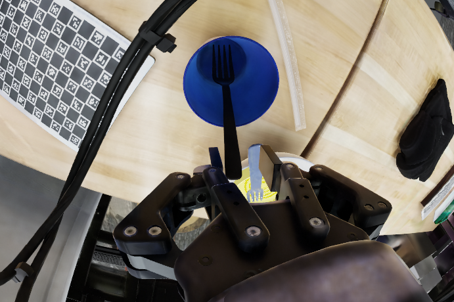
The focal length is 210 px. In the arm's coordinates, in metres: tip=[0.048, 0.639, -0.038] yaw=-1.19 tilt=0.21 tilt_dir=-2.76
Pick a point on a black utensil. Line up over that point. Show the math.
Black utensil: pixel (232, 152)
Going straight down, the gripper lands at: (237, 152)
Gap right in the picture ~ -0.003 m
Gap up in the picture ~ 0.000 m
Picture right, in the arm's axes = (cos(yaw), sin(yaw)) = (cos(-1.19), sin(-1.19)) = (0.372, -0.928)
Picture up, in the arm's axes = (-sin(yaw), cos(yaw)) = (0.928, 0.372)
Move = gap right * picture right + gap up * picture up = -0.003 * (0.372, -0.928) + 0.000 * (0.928, 0.372) = (-0.001, 0.003) m
Goal = tip + move = (0.048, 0.639) + (-0.001, 0.003) = (0.047, 0.642) m
Length of the move = sqrt((-0.001)**2 + 0.003**2) = 0.003 m
Already lined up (within 0.02 m)? 0.003 < 0.02, so yes
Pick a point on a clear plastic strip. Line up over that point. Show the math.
Clear plastic strip: pixel (286, 50)
Going straight down, the gripper lands at: (237, 152)
Gap right in the picture ~ 0.080 m
Gap up in the picture ~ 0.073 m
Picture right, in the arm's axes = (cos(yaw), sin(yaw)) = (cos(-1.19), sin(-1.19)) = (0.372, -0.928)
Picture up, in the arm's axes = (-sin(yaw), cos(yaw)) = (0.928, 0.372)
Move = gap right * picture right + gap up * picture up = 0.080 * (0.372, -0.928) + 0.073 * (0.928, 0.372) = (0.098, -0.047) m
Goal = tip + move = (0.048, 0.639) + (0.098, -0.047) = (0.146, 0.592) m
Length of the move = sqrt(0.098**2 + (-0.047)**2) = 0.109 m
Already lined up (within 0.02 m)? 0.109 >= 0.02, so no
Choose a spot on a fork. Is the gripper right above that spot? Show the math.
Fork: pixel (254, 186)
Going straight down, the gripper lands at: (237, 152)
Gap right in the picture ~ 0.042 m
Gap up in the picture ~ -0.102 m
Picture right, in the arm's axes = (cos(yaw), sin(yaw)) = (cos(-1.19), sin(-1.19)) = (0.372, -0.928)
Picture up, in the arm's axes = (-sin(yaw), cos(yaw)) = (0.928, 0.372)
Move = gap right * picture right + gap up * picture up = 0.042 * (0.372, -0.928) + (-0.102) * (0.928, 0.372) = (-0.079, -0.077) m
Goal = tip + move = (0.048, 0.639) + (-0.079, -0.077) = (-0.031, 0.562) m
Length of the move = sqrt((-0.079)**2 + (-0.077)**2) = 0.110 m
Lined up (within 0.02 m)? 0.110 >= 0.02, so no
